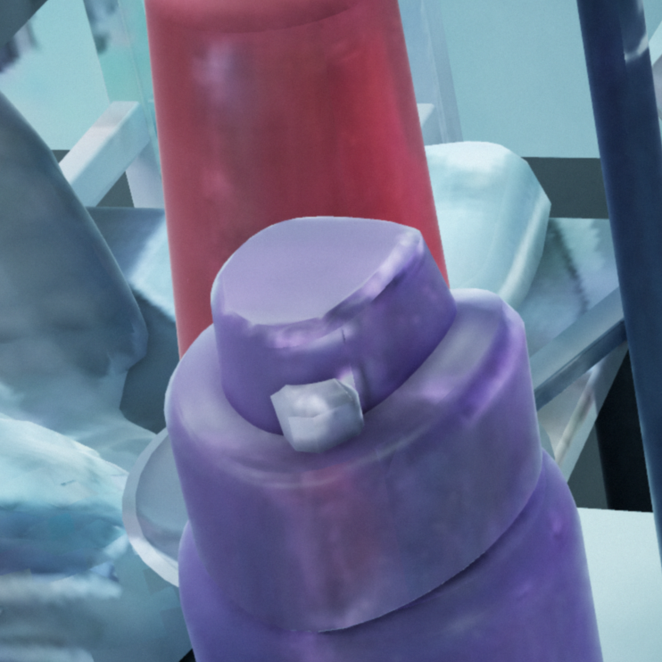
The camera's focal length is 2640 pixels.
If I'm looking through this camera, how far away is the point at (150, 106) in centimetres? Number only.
253.0
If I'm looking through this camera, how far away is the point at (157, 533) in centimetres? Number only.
75.1
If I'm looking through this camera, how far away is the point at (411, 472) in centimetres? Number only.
53.7
